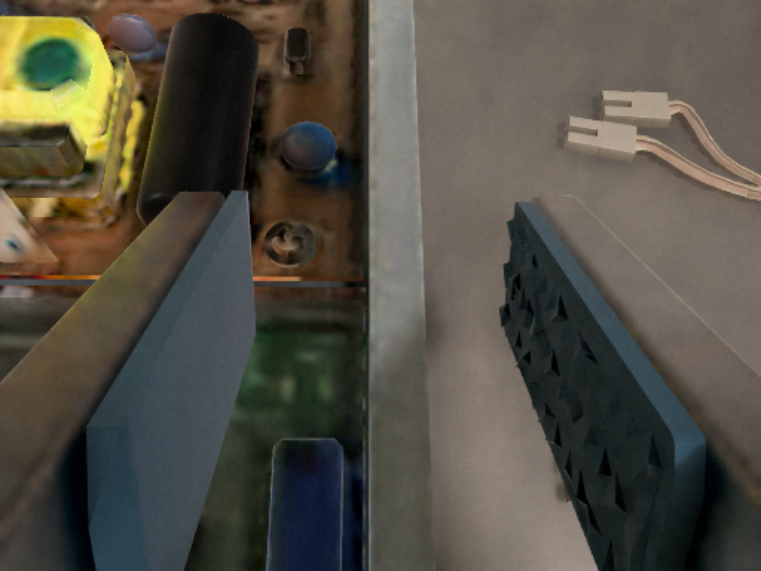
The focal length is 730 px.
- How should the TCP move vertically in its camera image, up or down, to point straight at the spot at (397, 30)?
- Up
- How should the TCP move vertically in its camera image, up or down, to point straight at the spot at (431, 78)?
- Up
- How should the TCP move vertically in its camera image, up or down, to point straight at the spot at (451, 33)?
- Up
